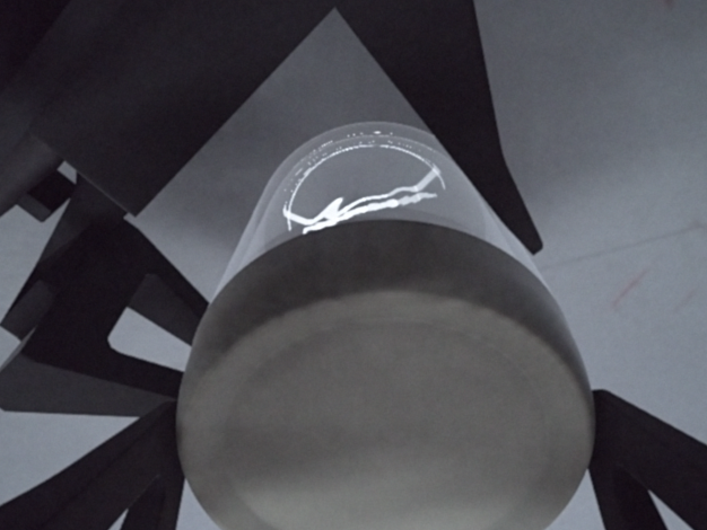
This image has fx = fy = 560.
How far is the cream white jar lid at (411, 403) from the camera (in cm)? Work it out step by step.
True size ≈ 7.3 cm
Endpoints: (178, 403), (593, 403)
Size in pixels = 593 − 178 = 415 px
Depth = focal length × true size ÷ size in pixels = 560 × 7.3 ÷ 415 = 9.9 cm
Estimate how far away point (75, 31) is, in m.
0.085
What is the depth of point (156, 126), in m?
0.092
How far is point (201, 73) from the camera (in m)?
0.089
